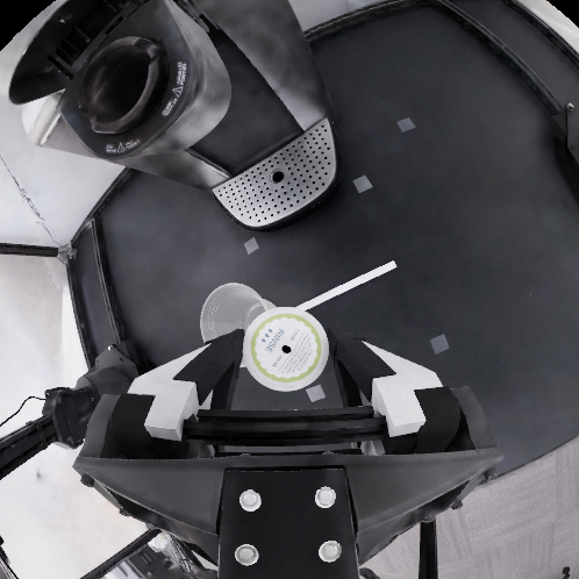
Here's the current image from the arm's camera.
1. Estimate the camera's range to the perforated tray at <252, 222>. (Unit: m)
0.345 m
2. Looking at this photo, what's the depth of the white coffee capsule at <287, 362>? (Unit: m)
0.157 m
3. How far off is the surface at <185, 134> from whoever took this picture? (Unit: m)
0.149 m
